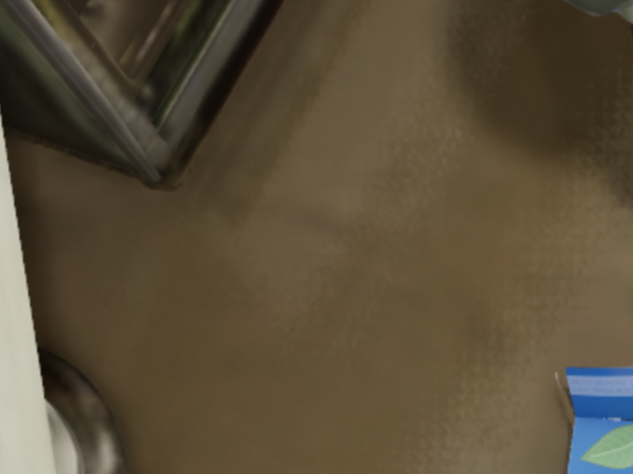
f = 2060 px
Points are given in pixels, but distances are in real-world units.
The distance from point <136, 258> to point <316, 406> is 147 mm.
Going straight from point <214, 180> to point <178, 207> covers 25 mm.
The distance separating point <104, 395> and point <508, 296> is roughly 230 mm.
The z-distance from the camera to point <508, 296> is 1104 mm.
